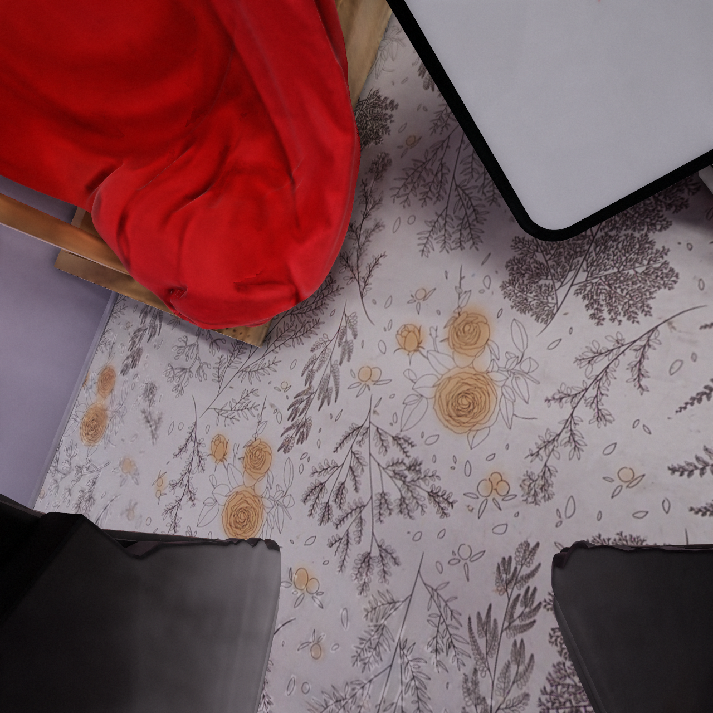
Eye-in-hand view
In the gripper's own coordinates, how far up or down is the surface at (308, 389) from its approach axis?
Down by 10.6 cm.
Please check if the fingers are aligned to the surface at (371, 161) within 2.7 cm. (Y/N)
N.
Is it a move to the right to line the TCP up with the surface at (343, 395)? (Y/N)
N.
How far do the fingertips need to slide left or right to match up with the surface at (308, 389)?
Left by 4.4 cm.
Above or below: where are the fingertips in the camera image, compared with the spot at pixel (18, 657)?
Above.
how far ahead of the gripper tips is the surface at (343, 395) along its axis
Around 25.2 cm.
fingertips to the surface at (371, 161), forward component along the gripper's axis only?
Around 34.9 cm.
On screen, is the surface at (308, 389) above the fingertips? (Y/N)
Y.
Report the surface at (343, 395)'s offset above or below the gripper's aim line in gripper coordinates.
Down by 10.2 cm.
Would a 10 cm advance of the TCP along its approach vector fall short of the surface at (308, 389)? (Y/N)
Y.
